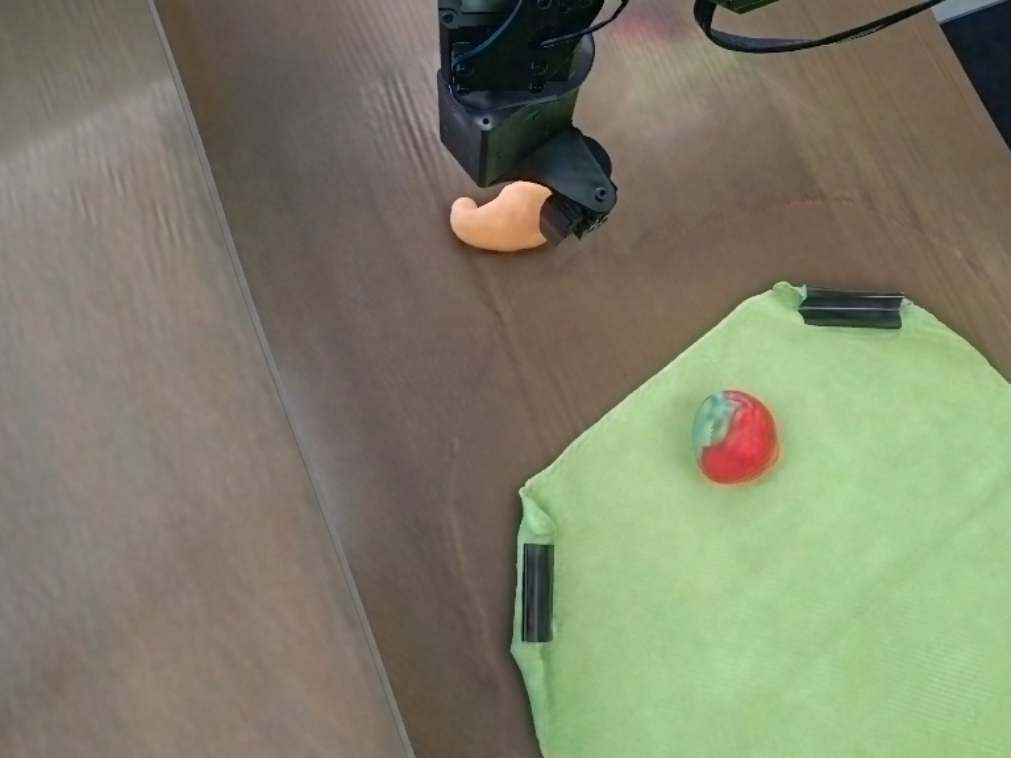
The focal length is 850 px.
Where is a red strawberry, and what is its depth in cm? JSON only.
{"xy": [727, 458], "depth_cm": 38.2}
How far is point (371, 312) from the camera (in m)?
0.430
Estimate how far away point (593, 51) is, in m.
0.294
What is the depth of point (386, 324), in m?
0.429
